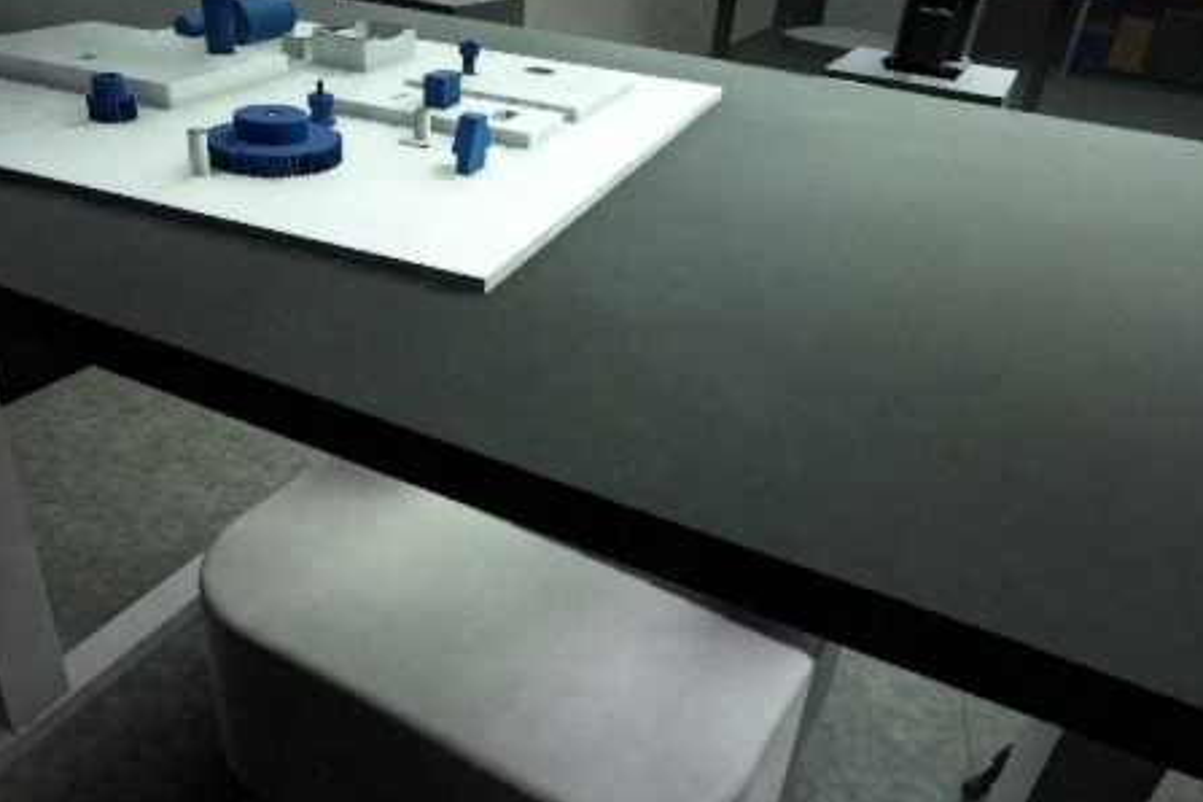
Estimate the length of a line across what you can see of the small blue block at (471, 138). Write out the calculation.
Physical size ~ 2.9 cm
Edges: (465, 177), (476, 113)
Apparent size = sqrt((476 - 465)**2 + (177 - 113)**2) = 65 px
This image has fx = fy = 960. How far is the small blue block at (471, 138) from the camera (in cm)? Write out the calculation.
Depth = focal length * physical size / apparent size = 960 * 2.9 / 65 = 42.8 cm
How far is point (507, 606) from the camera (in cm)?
101.5
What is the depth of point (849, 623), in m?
0.234
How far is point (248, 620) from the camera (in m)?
0.969
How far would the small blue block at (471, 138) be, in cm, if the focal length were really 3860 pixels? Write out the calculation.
Depth = focal length * physical size / apparent size = 3860 * 2.9 / 65 = 172.2 cm
